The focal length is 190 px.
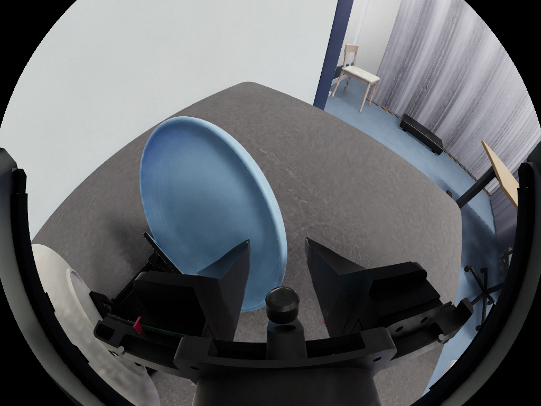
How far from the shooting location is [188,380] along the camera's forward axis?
0.514ft

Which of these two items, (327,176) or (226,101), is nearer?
(327,176)

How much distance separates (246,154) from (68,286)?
0.558 feet

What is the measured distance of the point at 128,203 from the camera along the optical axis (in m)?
0.288

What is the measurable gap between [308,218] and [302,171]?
0.331 feet

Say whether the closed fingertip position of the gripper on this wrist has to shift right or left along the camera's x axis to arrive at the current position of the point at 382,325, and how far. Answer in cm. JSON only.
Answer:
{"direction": "right", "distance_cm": 2.9}

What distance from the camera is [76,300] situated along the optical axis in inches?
2.99

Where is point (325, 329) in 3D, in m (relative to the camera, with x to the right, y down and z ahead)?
(0.073, 0.169, 0.214)

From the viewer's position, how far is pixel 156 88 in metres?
0.355

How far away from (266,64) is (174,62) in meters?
0.389

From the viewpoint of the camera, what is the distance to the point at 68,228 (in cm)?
23.8

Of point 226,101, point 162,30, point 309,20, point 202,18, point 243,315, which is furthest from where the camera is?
point 309,20

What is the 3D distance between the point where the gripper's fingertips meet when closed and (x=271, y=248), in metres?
0.019

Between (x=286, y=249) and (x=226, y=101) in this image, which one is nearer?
(x=286, y=249)

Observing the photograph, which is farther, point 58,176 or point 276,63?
point 276,63

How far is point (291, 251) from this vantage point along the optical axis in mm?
273

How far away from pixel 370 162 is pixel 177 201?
0.400 m

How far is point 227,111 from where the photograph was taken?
1.504 ft

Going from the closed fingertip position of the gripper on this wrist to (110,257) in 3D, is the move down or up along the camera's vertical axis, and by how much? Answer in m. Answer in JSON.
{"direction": "down", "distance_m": 0.059}

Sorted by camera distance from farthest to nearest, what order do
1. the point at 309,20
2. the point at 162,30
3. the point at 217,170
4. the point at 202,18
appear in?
the point at 309,20 → the point at 202,18 → the point at 162,30 → the point at 217,170

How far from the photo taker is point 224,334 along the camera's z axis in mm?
76

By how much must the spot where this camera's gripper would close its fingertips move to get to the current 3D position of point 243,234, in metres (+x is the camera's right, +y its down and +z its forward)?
(-0.030, -0.002, 0.033)

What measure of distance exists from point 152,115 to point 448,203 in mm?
815

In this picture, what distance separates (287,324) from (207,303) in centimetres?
3.2

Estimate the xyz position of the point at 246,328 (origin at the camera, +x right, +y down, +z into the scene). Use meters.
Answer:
(-0.031, 0.159, 0.209)

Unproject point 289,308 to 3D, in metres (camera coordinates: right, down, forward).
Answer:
(0.005, 0.029, 0.047)

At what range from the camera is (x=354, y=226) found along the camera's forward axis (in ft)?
0.999
